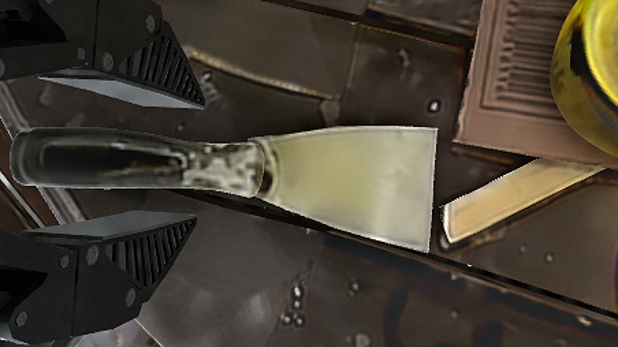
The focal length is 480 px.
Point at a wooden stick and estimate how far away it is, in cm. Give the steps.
Position in the image: (528, 183)
Endpoints: (444, 226), (573, 162)
Apparent size = √((573 - 444)² + (226 - 162)²) = 144 px
Actual size ≈ 6.3 cm
Depth = focal length × actual size / apparent size = 480 × 6.3 / 144 = 21.0 cm
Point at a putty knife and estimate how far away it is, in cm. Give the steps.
Position in the image: (341, 186)
Endpoints: (9, 163), (433, 190)
Apparent size = √((433 - 9)² + (190 - 163)²) = 425 px
Actual size ≈ 19.0 cm
Depth = focal length × actual size / apparent size = 480 × 19.0 / 425 = 21.5 cm
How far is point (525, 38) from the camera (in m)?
0.215
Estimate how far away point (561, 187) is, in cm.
21.1
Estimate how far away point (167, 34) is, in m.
0.168
